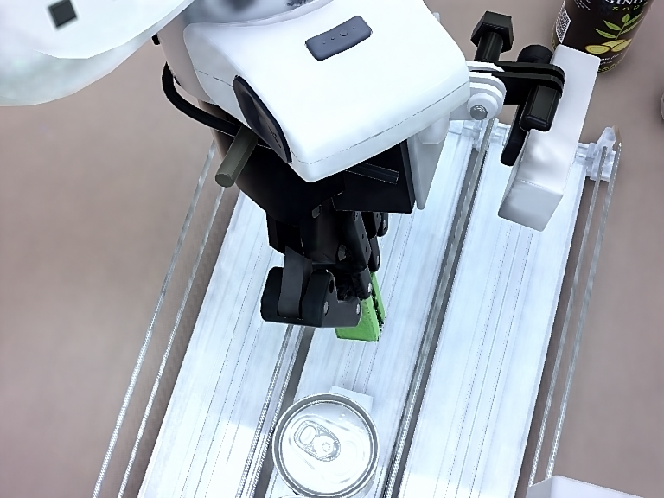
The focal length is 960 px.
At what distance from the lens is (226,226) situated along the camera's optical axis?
63.2cm

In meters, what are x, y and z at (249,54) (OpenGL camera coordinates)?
(-0.026, 0.062, -0.307)

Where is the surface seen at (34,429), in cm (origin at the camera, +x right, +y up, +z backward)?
(-18.4, -11.1, -59.5)

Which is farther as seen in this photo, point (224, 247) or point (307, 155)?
point (224, 247)

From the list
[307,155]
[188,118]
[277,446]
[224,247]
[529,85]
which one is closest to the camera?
[307,155]

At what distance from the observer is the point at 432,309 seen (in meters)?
0.61

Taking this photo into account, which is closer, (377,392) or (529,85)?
(529,85)

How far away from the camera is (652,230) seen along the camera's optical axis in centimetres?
62.3

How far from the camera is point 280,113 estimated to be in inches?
11.65

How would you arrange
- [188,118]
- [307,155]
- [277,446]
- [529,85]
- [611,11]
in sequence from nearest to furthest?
1. [307,155]
2. [529,85]
3. [277,446]
4. [611,11]
5. [188,118]

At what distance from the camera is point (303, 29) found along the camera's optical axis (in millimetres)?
310

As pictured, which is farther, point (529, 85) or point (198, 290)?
point (198, 290)

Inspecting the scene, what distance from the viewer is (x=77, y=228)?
2.082 feet

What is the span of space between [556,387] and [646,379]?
5.6cm

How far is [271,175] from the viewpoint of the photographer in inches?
14.64

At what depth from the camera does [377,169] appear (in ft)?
1.15

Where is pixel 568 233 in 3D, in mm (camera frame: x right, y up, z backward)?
(151, 10, -614)

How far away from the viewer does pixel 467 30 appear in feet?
2.20

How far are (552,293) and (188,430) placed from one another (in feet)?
0.79

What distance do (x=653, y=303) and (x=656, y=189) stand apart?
0.08 metres

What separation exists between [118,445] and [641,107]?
1.335ft

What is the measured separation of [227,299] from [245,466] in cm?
13.4

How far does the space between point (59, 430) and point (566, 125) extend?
1.264ft
